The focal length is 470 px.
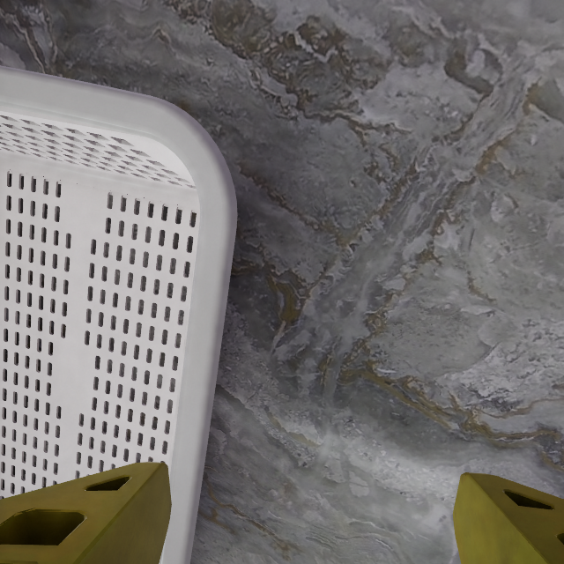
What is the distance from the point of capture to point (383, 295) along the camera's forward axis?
252mm

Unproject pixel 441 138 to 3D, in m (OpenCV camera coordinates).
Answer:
(0.079, -0.070, 0.229)

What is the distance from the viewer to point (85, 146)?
20.9cm

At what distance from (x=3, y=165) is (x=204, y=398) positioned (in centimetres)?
22.3

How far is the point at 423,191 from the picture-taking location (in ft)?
0.775

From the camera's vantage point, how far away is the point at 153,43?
25.6 cm

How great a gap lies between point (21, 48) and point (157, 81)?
91 millimetres

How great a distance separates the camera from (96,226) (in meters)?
0.284

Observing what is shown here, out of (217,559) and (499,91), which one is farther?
(217,559)

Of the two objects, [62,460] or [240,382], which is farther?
[62,460]

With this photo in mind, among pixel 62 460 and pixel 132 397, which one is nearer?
pixel 132 397

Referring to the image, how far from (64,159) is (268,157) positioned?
0.112m

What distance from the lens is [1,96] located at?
0.541 ft

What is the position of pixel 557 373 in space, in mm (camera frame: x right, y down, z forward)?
(140, 47, 238)

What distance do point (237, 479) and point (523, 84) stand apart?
0.274 m

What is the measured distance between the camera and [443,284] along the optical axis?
24.3 cm

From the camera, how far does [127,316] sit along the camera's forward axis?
0.959 feet

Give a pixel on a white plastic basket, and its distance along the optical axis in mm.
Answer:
[55,103], 160 mm
